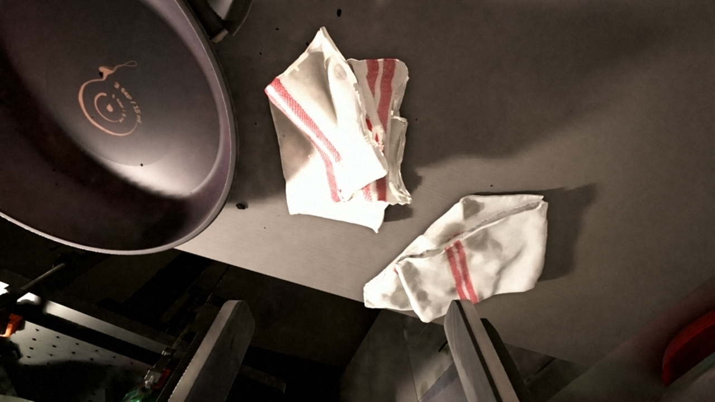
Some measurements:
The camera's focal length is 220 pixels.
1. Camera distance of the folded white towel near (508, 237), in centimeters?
Estimated at 29.8 cm.
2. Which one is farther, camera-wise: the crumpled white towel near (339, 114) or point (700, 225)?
That would be point (700, 225).
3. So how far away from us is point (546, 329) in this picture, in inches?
I'd say 15.5 in.
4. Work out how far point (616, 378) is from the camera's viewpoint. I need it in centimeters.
Depth: 45.5 cm.
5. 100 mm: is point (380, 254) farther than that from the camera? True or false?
true
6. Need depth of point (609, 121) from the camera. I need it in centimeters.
25.4 cm, roughly.
